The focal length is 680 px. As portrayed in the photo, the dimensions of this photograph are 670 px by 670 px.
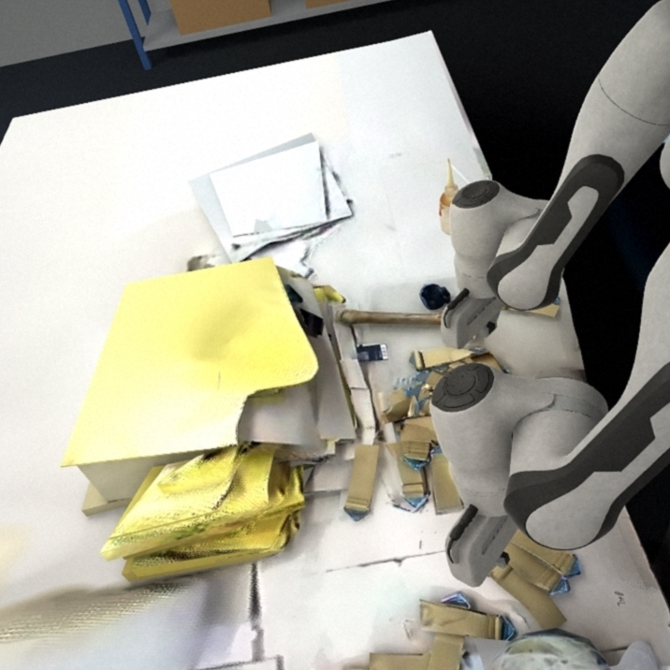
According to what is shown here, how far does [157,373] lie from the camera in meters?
1.175

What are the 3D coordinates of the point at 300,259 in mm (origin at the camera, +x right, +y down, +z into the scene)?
(-78, -171, 1547)

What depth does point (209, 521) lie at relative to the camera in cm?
103.4

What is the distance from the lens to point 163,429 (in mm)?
1079

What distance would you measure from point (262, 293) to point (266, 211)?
1.397 ft

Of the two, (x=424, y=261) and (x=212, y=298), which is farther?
(x=424, y=261)

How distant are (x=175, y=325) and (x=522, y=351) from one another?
0.643m

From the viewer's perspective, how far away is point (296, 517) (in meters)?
1.103

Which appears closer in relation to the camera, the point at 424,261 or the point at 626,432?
the point at 626,432

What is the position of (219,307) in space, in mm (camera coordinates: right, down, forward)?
(-217, -52, 1283)

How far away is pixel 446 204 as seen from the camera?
1.457 metres

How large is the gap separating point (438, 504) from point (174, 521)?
0.413 metres

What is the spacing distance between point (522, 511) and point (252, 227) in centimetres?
113.0

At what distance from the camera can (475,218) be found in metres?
0.988

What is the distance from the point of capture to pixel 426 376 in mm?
1255

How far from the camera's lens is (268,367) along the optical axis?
115.5cm

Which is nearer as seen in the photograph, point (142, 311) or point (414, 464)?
point (414, 464)
